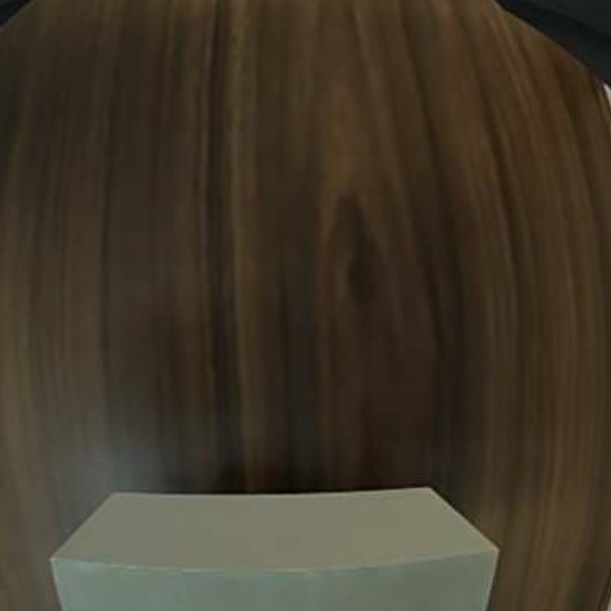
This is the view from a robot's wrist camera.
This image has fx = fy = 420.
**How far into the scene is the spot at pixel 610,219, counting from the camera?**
17.8 centimeters

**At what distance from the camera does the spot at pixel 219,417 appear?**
13.9 centimeters

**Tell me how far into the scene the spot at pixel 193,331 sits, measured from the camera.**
14.1 centimeters

